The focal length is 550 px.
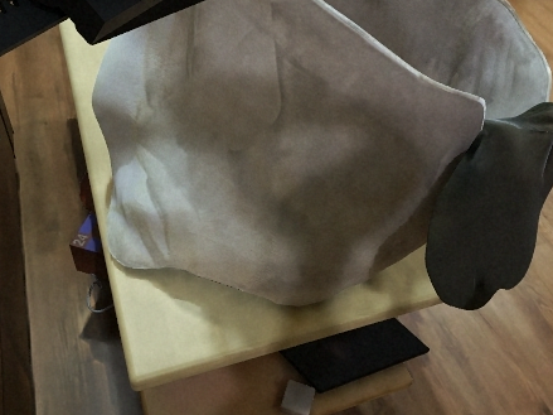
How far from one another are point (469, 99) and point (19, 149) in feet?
4.294

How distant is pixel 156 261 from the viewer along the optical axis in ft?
2.300

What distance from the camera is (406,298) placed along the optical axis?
734 mm

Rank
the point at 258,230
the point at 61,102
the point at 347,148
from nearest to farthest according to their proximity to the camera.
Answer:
1. the point at 347,148
2. the point at 258,230
3. the point at 61,102

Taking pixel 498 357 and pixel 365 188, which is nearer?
pixel 365 188

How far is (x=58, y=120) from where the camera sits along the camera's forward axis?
154.2 cm

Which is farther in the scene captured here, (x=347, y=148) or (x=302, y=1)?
(x=347, y=148)

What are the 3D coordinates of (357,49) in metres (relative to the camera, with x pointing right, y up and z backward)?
(0.070, 0.136, -0.471)

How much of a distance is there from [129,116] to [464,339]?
0.896 m

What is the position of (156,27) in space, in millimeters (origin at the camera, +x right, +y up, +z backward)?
(-139, 209, -632)

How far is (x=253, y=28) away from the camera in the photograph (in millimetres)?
516

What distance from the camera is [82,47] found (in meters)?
1.032

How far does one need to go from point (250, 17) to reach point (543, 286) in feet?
3.690

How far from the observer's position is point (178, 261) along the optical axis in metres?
0.694

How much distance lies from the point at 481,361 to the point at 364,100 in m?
0.893

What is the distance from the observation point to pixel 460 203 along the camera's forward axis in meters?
0.501

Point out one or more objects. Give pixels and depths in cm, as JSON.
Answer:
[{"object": "dark cloth", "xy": [507, 178], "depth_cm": 49.8}]

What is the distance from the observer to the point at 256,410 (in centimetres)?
93.4
